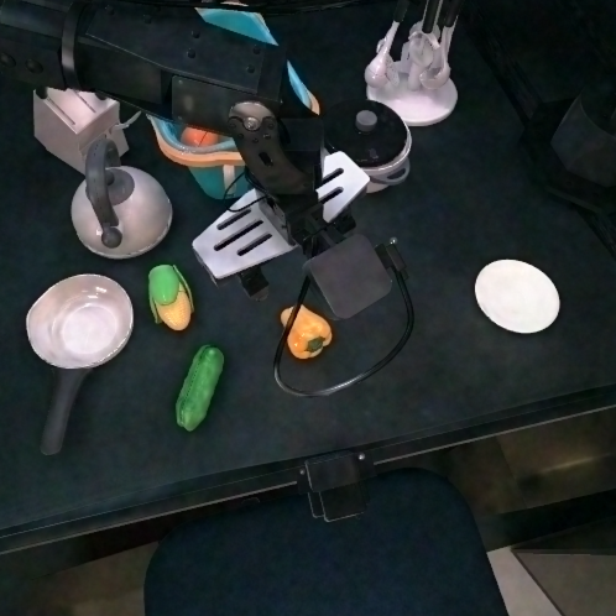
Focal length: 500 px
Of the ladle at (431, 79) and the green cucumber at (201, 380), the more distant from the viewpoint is the ladle.
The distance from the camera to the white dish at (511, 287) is 24.3 inches.
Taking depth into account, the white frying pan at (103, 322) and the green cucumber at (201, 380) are 6.0 inches apart.
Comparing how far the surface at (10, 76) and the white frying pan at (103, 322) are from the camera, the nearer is the surface at (10, 76).
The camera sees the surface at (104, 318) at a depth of 22.9 inches.
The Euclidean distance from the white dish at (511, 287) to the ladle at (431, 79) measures 12.5 inches.
